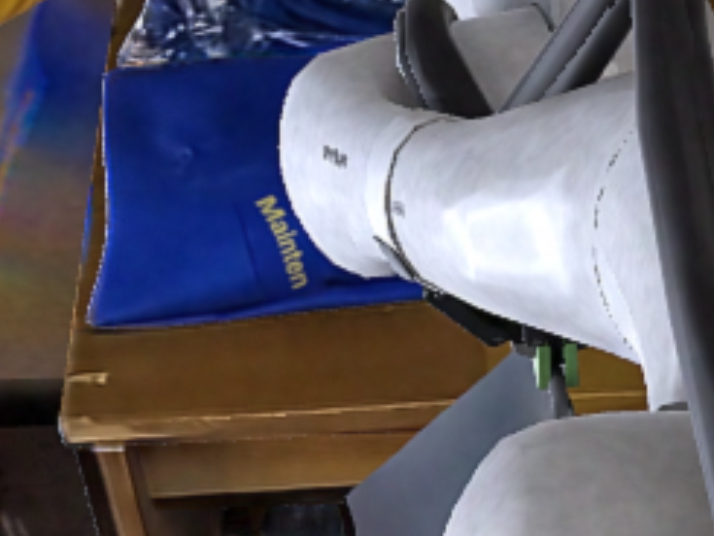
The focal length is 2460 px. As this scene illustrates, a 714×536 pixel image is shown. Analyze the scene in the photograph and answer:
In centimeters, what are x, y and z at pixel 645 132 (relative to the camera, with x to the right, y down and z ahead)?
(6.9, -3.2, 58.9)

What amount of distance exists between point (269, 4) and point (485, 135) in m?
0.913

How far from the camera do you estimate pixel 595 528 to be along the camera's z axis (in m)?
0.593

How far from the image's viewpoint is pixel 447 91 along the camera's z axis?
0.920 meters

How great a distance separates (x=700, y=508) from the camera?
0.596m

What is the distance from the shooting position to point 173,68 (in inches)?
66.86

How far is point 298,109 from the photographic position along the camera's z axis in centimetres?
97.2

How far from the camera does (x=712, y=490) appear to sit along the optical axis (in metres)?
0.564

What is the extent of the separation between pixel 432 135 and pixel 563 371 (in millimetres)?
421

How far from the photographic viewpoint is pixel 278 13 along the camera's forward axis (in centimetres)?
171.9

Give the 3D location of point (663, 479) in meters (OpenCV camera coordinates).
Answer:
(0.075, 0.052, 0.602)

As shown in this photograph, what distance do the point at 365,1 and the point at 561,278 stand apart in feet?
3.123

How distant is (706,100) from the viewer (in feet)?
1.941

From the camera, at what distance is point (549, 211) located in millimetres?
778

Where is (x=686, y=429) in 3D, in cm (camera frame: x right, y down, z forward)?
(8.3, 4.1, 62.0)
